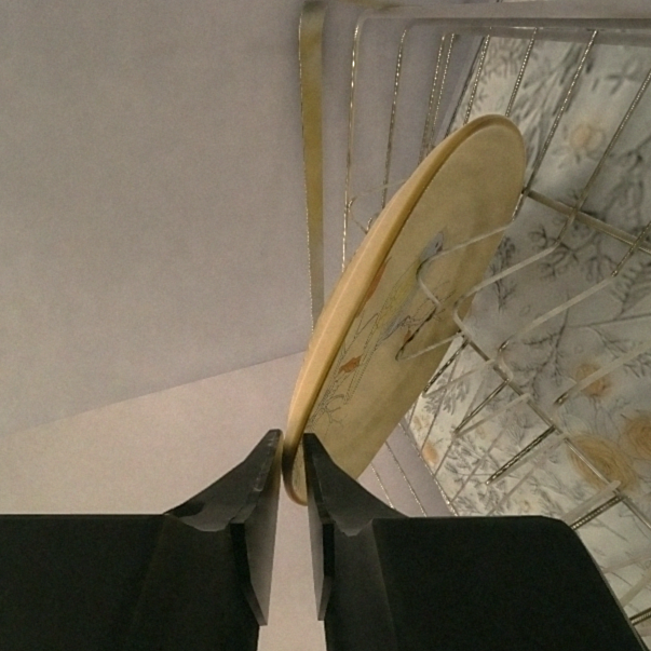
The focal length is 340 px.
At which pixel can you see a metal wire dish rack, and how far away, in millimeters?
(608, 12), 101 millimeters

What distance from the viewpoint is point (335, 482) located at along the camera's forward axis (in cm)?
8.7

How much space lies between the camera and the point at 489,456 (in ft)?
1.048

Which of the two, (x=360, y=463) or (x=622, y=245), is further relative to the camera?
(x=360, y=463)

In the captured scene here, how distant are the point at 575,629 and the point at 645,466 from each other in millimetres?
235

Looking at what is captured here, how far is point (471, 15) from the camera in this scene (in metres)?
0.139

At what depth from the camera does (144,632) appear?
25mm

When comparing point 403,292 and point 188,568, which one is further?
point 403,292

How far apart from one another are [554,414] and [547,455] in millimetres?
115

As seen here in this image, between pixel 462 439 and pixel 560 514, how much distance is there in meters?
0.106

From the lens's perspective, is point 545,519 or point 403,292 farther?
point 403,292

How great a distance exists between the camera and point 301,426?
0.108m

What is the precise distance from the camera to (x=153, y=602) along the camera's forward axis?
0.027 m

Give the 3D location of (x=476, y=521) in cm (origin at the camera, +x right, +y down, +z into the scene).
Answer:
(1.4, 1.9, 3.3)

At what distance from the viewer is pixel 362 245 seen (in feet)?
0.392

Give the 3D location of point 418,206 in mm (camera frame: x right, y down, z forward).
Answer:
(36, -47, 145)

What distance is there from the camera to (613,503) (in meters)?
0.133

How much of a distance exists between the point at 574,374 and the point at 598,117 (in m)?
0.139
